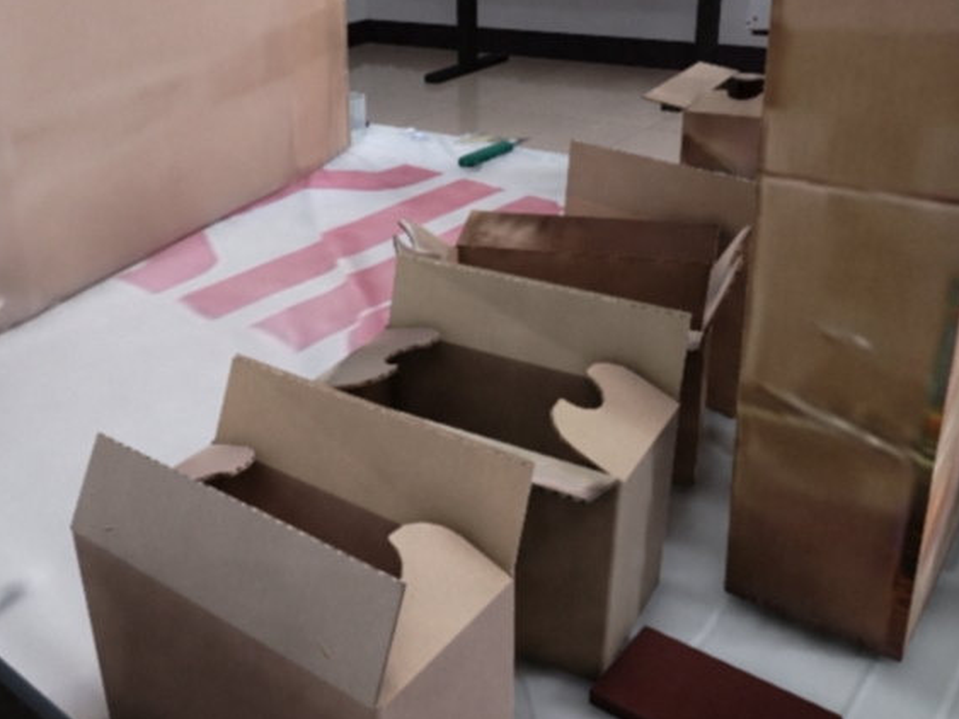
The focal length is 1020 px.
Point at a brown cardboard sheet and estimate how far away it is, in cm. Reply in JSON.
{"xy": [152, 40], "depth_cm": 122.8}
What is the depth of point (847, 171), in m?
0.52
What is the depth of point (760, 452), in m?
0.61
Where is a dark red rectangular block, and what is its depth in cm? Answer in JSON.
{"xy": [736, 713], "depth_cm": 56.3}
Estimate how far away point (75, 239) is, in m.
1.18
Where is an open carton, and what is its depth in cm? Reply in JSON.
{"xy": [263, 648], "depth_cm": 45.8}
